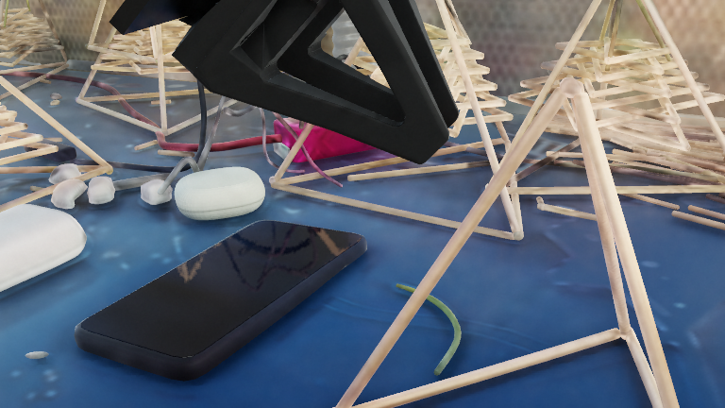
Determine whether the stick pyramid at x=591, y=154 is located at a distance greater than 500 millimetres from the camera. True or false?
False.
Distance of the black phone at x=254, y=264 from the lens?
475 millimetres.
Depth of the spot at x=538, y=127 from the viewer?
281 millimetres.
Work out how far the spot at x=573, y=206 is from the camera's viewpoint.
557 millimetres.
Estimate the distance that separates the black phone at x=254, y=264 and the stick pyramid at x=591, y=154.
249 millimetres.
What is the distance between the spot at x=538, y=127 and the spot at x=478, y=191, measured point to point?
315 millimetres.
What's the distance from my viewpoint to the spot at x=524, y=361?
374 millimetres.
